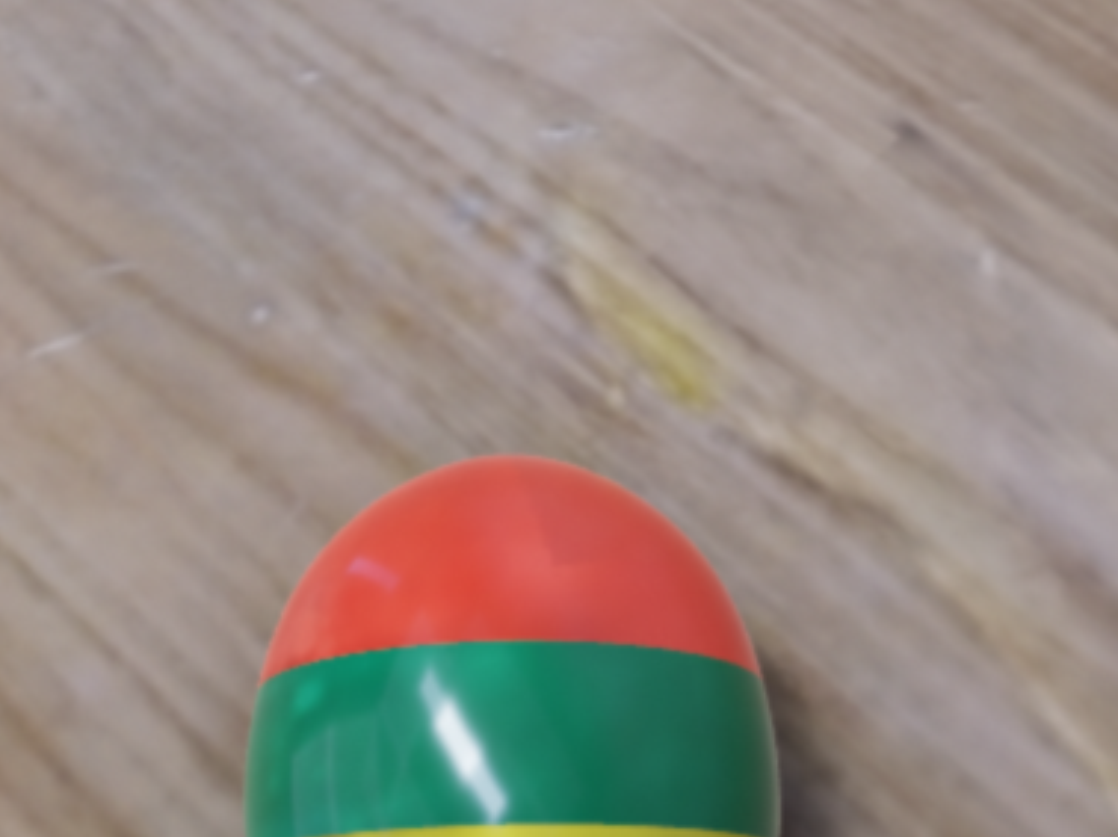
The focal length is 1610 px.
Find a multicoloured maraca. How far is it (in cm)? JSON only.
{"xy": [578, 800], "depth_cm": 14.7}
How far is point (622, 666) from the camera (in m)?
0.15
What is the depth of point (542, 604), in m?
0.15
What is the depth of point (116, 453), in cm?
22.8
